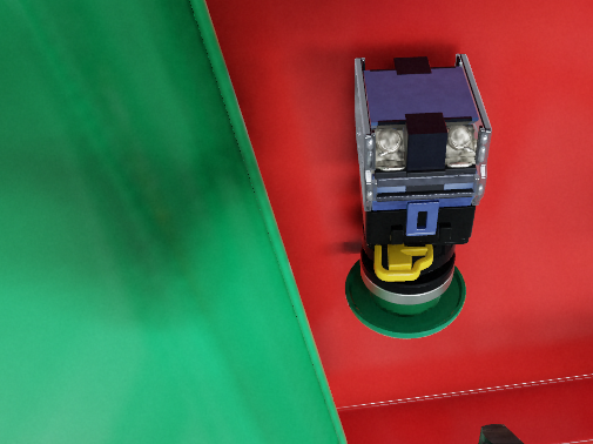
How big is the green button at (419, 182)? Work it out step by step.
Physical size: about 7.9 cm
Edge pixels: (413, 338), (425, 56)
Size in the image = sqrt((425 - 413)^2 + (338 - 56)^2) = 282 px
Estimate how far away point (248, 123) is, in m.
0.181
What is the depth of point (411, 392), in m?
0.291
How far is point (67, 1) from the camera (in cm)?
10.1
